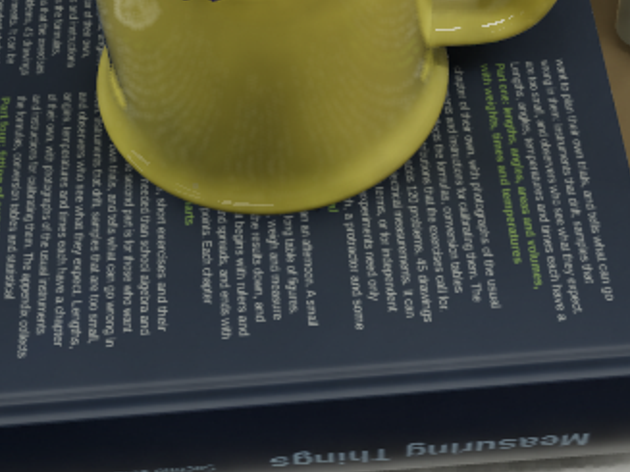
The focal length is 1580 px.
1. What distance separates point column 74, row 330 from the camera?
Roughly 0.394 m.
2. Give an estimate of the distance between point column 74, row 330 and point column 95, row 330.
About 0.005 m apart.
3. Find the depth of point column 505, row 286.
The depth is 0.396 m.
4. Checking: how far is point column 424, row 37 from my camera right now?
0.404 m.
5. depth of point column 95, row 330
The depth is 0.394 m.
